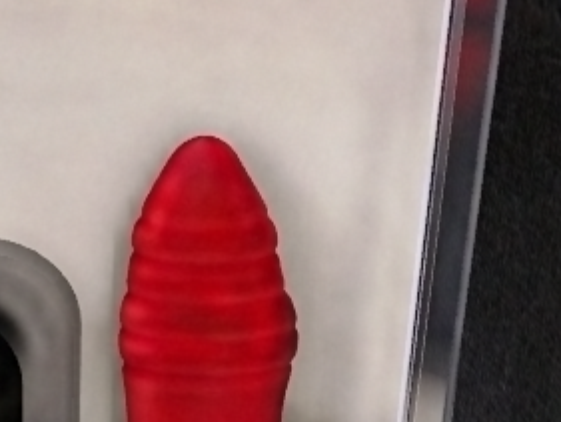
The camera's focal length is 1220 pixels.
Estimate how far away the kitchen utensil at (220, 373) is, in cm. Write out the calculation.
True size ≈ 2.3 cm
Endpoints: (121, 373), (291, 373)
Size in pixels = 291 - 121 = 170 px
Distance = focal length · true size / size in pixels = 1220 · 2.3 / 170 = 16.5 cm
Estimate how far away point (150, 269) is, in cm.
15.9
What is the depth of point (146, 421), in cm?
16.5
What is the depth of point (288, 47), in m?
0.16
